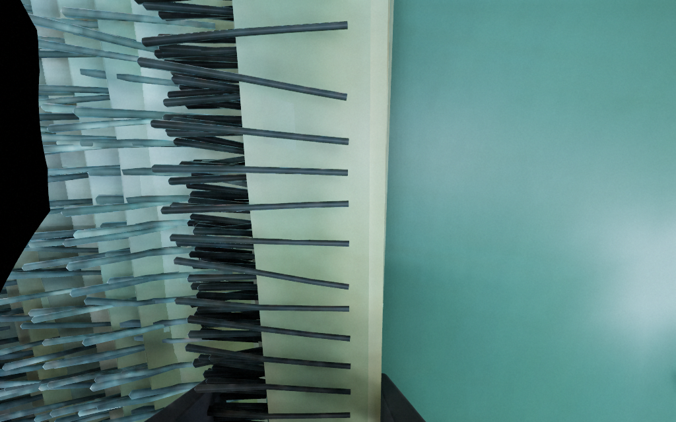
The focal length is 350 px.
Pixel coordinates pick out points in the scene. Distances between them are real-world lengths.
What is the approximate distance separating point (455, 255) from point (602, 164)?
0.173 ft

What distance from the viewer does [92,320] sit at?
4.68 inches

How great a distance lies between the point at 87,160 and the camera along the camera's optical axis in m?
0.105

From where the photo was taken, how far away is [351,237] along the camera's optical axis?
0.272 ft

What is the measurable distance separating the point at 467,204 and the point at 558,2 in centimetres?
6.2

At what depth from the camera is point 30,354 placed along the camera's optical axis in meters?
0.120

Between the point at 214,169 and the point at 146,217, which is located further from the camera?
the point at 146,217

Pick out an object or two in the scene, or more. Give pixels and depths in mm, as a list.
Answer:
- pale green strip (328, 123): 76 mm

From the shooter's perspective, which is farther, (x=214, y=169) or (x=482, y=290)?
(x=482, y=290)

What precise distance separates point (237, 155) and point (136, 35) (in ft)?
0.138

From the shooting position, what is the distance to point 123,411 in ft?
0.411

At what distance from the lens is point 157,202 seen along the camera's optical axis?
0.110 metres

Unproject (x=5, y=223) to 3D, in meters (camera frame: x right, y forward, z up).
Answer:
(-0.013, 0.014, -0.001)

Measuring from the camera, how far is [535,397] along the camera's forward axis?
133 mm

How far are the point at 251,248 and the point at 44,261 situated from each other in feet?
0.242

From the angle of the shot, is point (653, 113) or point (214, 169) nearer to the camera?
point (214, 169)

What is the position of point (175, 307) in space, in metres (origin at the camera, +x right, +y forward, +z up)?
(-0.055, 0.119, -0.033)

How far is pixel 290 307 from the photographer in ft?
0.285
